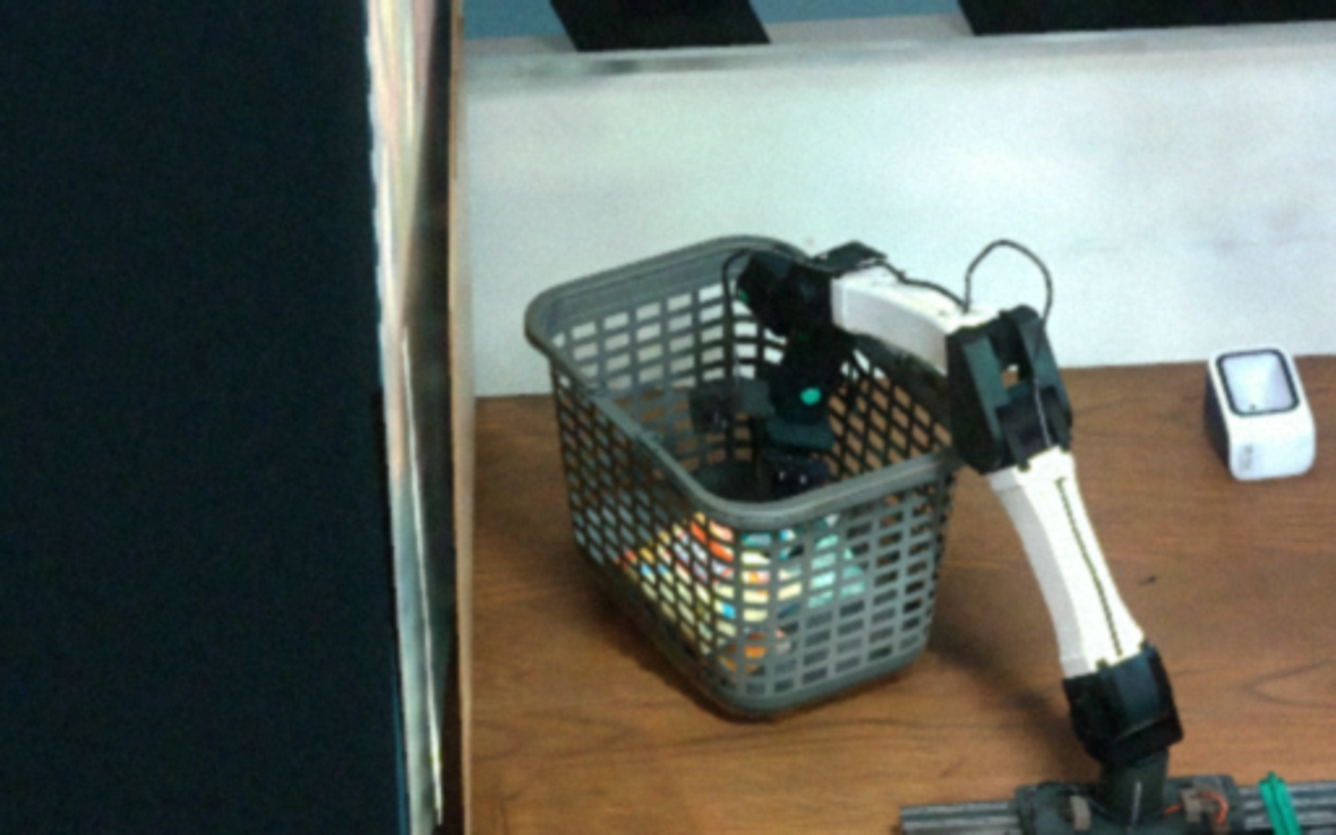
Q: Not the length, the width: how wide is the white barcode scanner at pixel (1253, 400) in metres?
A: 0.1 meters
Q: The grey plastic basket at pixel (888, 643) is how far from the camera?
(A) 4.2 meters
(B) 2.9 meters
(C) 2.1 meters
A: A
